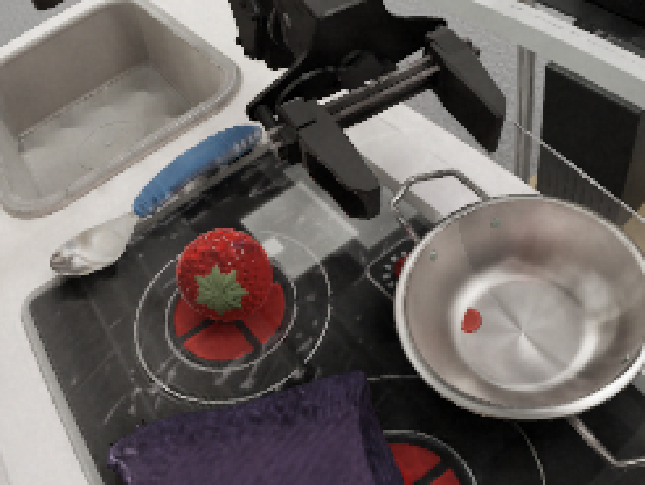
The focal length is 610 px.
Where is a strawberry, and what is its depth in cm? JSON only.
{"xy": [234, 281], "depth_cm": 23.7}
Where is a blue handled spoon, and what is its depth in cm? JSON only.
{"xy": [239, 140], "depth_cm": 33.2}
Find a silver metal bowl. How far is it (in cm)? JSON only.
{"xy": [557, 273], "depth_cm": 23.0}
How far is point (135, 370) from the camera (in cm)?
24.9
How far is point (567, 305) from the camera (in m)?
0.221
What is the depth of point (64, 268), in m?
0.291
